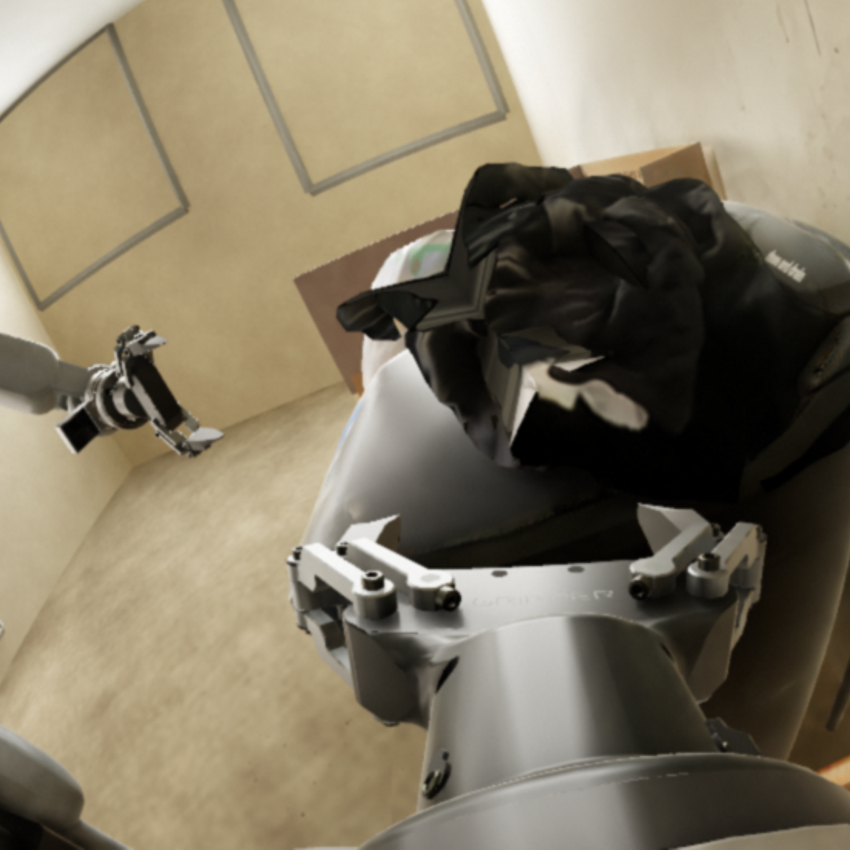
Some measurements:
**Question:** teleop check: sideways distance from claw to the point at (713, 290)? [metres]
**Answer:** 0.141 metres to the right

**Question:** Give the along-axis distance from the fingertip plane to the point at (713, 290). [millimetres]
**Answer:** about 123 millimetres

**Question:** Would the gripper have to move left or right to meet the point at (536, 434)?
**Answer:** right

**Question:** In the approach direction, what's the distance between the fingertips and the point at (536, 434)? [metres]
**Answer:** about 0.061 metres

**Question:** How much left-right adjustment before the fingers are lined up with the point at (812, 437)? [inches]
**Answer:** 7.3 inches to the right

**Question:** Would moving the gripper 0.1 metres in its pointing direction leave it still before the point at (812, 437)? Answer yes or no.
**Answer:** no

